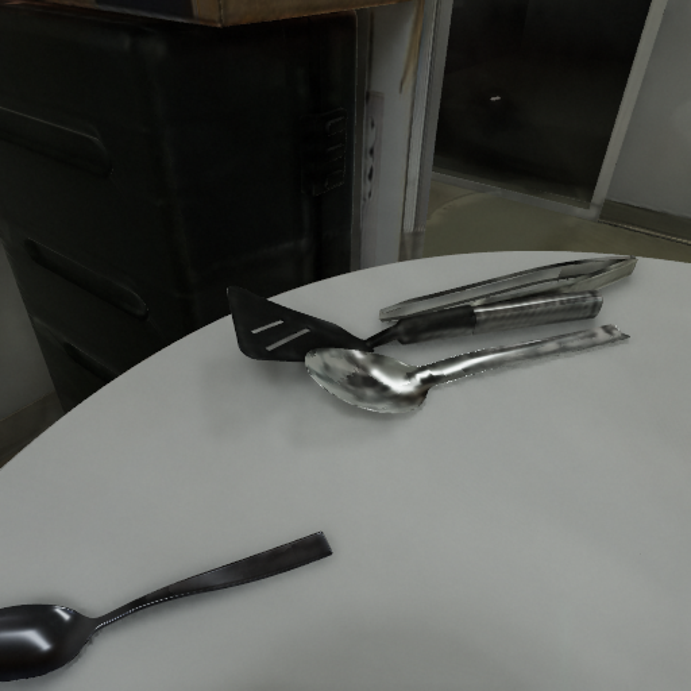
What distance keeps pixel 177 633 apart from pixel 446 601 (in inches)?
5.18

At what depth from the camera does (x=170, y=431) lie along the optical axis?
0.357 meters

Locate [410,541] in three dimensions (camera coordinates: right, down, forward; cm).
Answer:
(3.6, 10.8, 29.4)

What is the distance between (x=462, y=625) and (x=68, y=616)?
0.624 ft

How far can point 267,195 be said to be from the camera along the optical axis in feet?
2.368

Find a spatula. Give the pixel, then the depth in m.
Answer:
[522,313], 0.440 m

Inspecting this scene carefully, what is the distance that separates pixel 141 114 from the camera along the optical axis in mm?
554

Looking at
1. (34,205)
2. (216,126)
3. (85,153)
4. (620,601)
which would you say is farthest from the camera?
(34,205)

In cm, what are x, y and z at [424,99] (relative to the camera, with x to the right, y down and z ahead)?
(11.6, -36.1, 78.3)

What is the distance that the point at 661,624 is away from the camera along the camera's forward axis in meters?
0.260

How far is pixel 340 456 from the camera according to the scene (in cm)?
34.2

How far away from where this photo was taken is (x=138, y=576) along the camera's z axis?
27.6 centimetres

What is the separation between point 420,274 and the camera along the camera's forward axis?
52.7 cm

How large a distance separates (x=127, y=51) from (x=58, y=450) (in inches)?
15.58

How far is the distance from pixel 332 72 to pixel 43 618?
68.8 centimetres

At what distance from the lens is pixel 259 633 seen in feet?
0.835

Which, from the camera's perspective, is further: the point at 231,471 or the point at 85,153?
the point at 85,153

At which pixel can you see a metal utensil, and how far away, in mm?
(66, 629), 253 mm

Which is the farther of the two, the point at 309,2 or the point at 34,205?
the point at 34,205
